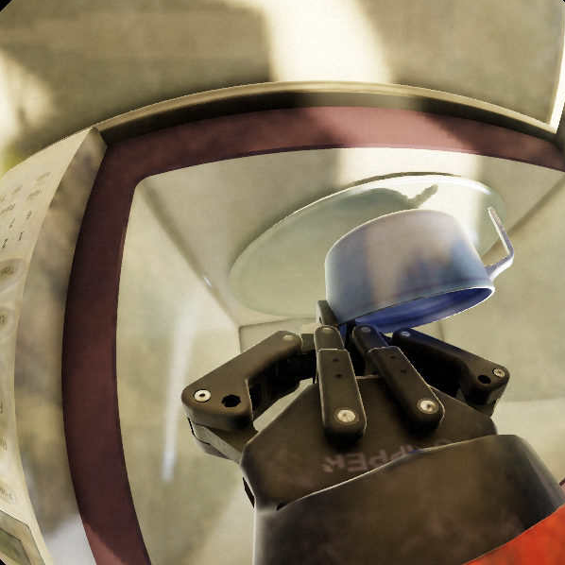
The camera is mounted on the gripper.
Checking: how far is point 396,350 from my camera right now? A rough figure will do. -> It's 10 cm away.
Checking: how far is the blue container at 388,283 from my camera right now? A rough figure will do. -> It's 12 cm away.
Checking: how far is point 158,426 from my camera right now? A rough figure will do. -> It's 12 cm away.
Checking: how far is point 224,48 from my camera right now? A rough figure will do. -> It's 12 cm away.
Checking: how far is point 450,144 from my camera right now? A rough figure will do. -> It's 14 cm away.
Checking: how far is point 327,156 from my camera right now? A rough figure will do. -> It's 14 cm away.
